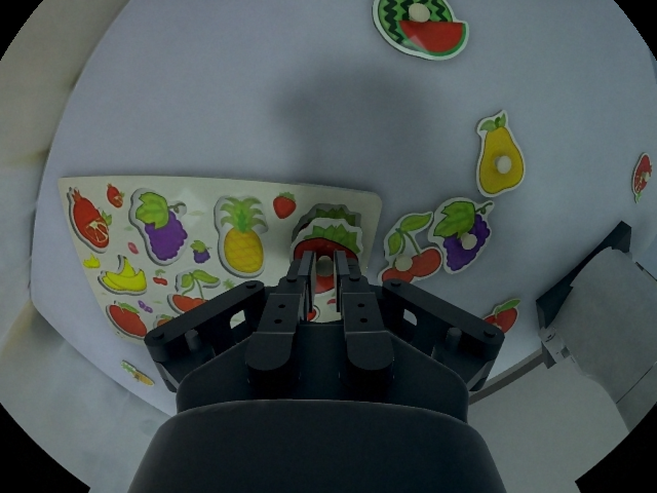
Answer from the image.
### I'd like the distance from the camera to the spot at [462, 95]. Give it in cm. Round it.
The spot at [462, 95] sits about 13 centimetres away.

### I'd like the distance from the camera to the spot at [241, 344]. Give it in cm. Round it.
The spot at [241, 344] sits about 8 centimetres away.

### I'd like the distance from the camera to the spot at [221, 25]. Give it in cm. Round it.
The spot at [221, 25] sits about 11 centimetres away.

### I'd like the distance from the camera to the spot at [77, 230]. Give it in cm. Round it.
The spot at [77, 230] sits about 17 centimetres away.

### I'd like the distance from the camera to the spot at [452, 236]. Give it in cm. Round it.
The spot at [452, 236] sits about 18 centimetres away.

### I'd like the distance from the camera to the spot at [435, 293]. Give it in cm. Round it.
The spot at [435, 293] sits about 22 centimetres away.

